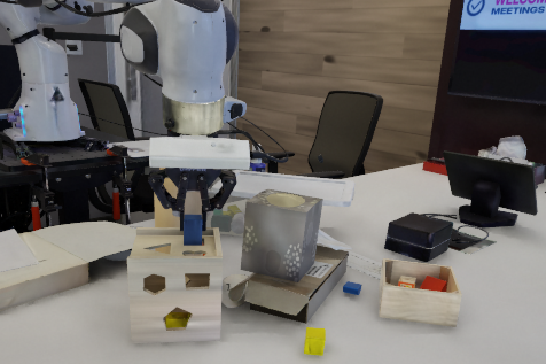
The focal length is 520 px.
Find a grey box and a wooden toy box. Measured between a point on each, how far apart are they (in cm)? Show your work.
Grey box: pixel (277, 233), depth ≈ 89.6 cm
Wooden toy box: pixel (157, 280), depth ≈ 90.4 cm
Gap in the image plane ≈ 22.4 cm
Depth gap = 90.4 - 89.6 = 0.8 cm
Total distance = √(gap in the image plane² + depth gap²) = √(22.4² + 0.8²) = 22.4 cm
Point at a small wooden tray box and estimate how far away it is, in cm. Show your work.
Position in the image: (439, 310)
Opposite edges: (378, 287), (462, 298)
Size in pixels = √((462 - 378)² + (298 - 287)²) = 85 px
Actual size ≈ 14.5 cm
Depth = focal length · actual size / size in pixels = 520 · 14.5 / 85 = 88.7 cm
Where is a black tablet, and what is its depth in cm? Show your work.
Position in the image: (486, 195)
Opposite edges: (488, 158), (494, 227)
Size in pixels = √((494 - 488)² + (227 - 158)²) = 69 px
Actual size ≈ 19.3 cm
Depth = focal length · actual size / size in pixels = 520 · 19.3 / 69 = 145.4 cm
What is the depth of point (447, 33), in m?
2.279
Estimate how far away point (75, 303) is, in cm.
90.6
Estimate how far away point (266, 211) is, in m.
0.891
